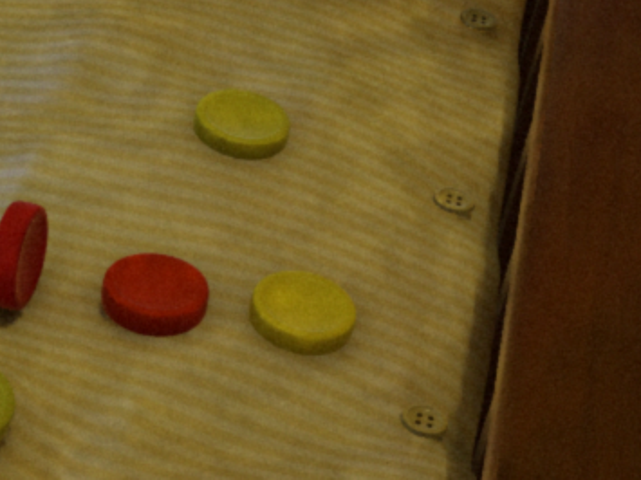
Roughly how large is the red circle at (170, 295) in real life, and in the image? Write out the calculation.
True size ≈ 3.2 cm
Opposite edges: (101, 295), (209, 295)
Apparent size = 209 − 101 = 108 px
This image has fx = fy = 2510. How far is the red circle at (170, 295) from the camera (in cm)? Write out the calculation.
Distance from the camera = focal length × true size ÷ apparent size = 2510 × 3.2 ÷ 108 = 74.4 cm
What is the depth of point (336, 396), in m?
0.733
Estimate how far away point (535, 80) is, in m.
1.159
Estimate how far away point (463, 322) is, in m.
0.770
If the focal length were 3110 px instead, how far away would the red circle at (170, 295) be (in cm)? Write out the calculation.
Distance from the camera = focal length × true size ÷ apparent size = 3110 × 3.2 ÷ 108 = 92.1 cm
